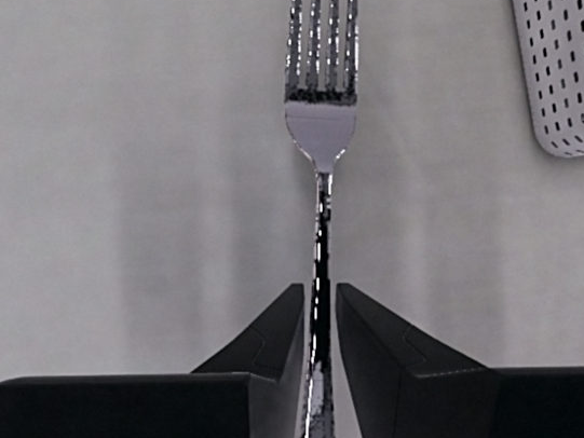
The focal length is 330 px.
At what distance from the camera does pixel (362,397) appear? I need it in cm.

7.6 centimeters

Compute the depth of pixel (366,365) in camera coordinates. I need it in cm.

7.2 centimeters

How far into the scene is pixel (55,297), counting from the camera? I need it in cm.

17.7 centimeters

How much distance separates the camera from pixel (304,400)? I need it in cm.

10.1 centimeters

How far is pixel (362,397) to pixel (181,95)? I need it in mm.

163 millimeters

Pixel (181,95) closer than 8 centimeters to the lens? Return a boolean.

false

